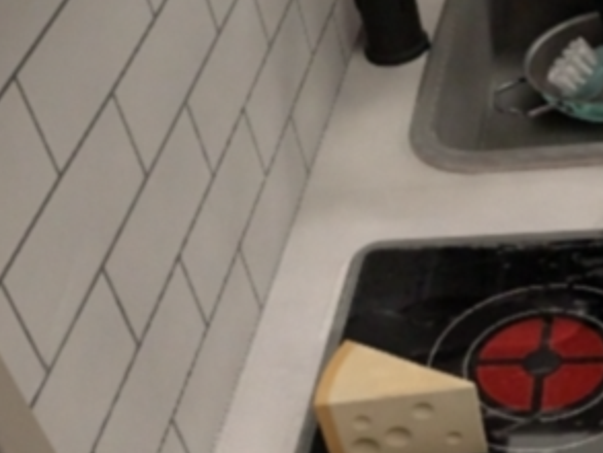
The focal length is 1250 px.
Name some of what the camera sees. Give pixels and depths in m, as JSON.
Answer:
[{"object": "yellow cheese", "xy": [385, 414], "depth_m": 0.444}]

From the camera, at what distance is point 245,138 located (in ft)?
1.815

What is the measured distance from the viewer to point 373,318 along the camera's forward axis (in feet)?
1.735

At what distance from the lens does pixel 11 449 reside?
9.02 inches

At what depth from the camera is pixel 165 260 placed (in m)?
0.468

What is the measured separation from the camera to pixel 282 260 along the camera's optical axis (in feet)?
1.912

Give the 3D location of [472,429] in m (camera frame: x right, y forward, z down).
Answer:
(0.061, 0.445, 0.073)

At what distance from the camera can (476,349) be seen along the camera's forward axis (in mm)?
499

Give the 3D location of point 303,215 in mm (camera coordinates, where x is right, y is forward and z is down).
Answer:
(1, 607, -5)

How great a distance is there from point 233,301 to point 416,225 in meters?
0.101

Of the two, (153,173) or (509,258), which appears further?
(509,258)

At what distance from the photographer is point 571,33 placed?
0.755m

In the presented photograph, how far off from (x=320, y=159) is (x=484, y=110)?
0.152m

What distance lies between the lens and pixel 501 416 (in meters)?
0.467

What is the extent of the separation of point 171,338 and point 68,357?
7.7 cm

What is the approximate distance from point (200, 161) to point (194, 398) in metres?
0.095

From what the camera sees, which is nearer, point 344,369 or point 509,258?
point 344,369
